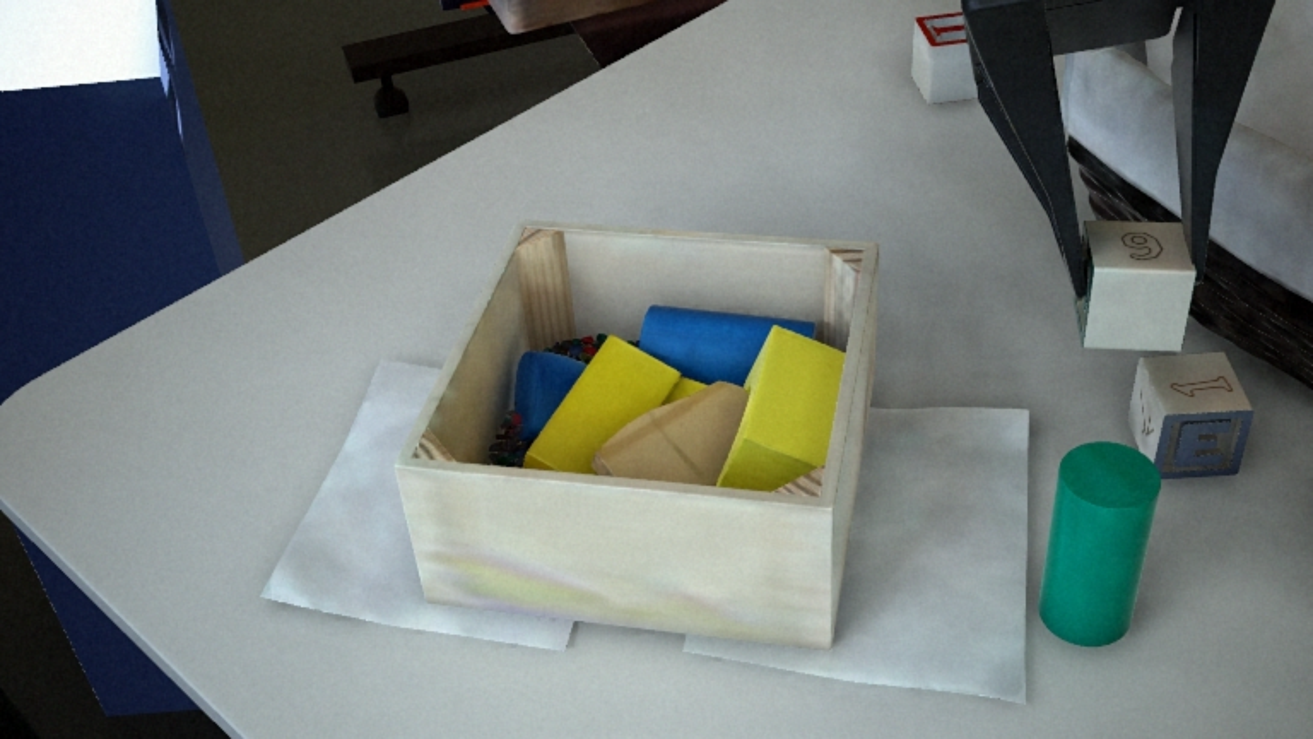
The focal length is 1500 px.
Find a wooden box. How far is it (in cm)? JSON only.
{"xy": [724, 577], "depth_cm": 44.9}
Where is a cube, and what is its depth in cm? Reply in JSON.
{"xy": [1159, 286], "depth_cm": 45.3}
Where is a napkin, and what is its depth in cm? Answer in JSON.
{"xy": [915, 591], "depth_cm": 47.8}
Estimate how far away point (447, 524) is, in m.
0.459
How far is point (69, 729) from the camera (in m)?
1.359
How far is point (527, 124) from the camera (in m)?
0.721
